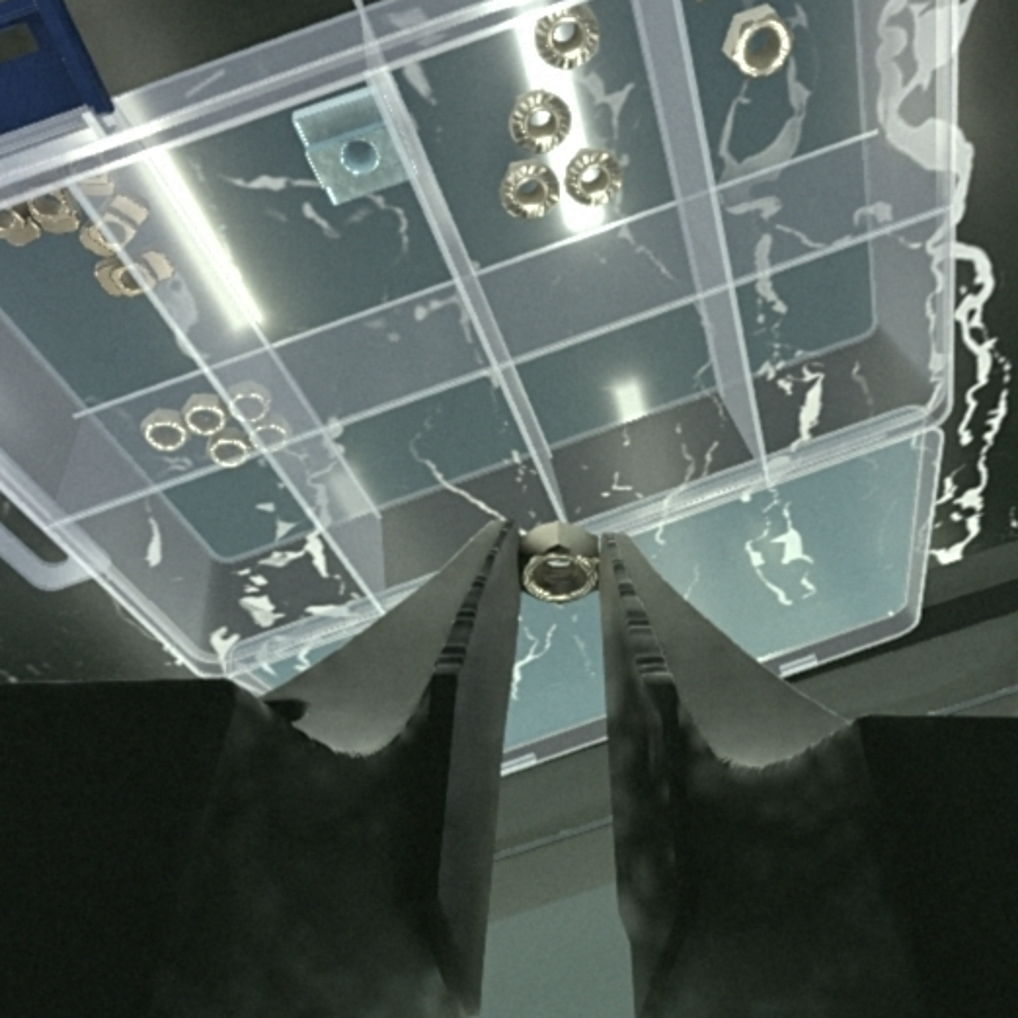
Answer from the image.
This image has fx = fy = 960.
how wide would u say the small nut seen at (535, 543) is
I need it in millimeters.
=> 12mm.
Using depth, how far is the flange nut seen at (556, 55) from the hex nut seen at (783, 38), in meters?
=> 0.048m.
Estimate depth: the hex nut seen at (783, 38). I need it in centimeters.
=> 19.8cm.
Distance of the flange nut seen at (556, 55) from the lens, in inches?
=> 7.5in.
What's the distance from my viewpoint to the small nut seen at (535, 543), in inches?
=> 5.7in.
